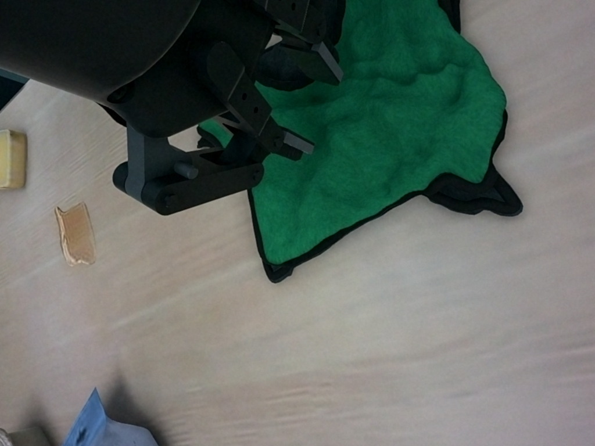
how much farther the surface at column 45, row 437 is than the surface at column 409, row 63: 211 millimeters
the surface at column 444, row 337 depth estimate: 214 millimeters
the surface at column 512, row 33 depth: 199 millimeters
